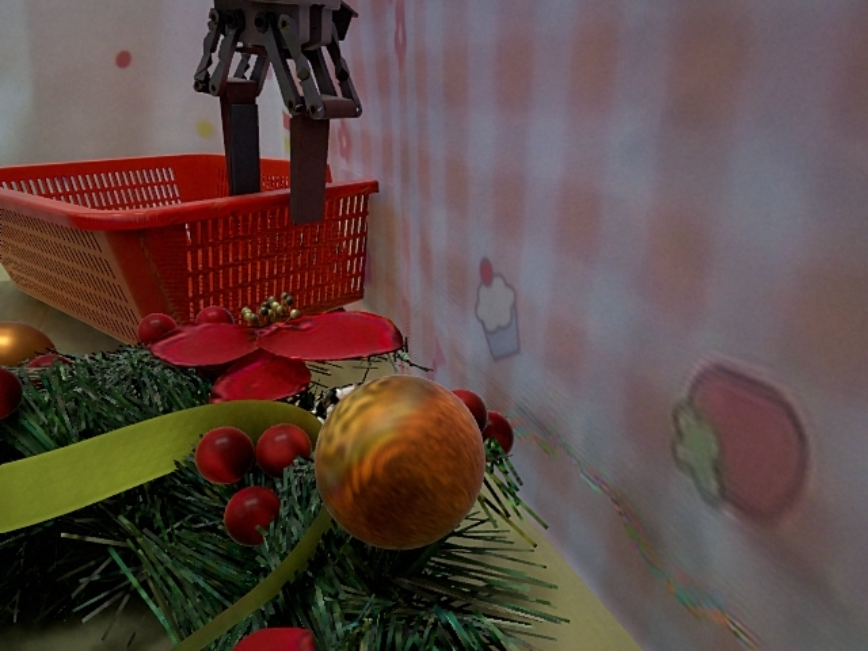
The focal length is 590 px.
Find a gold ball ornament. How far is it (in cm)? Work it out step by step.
Pixel: (398, 475)
Edges: (400, 374), (400, 549)
Apparent span = 549 - 374 = 175 px
Physical span ≈ 3.6 cm
Depth = focal length * physical span / apparent span = 590 * 3.6 / 175 = 12.1 cm
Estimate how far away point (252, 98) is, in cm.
37.7
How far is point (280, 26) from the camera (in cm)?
30.9
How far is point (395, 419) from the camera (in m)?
0.12
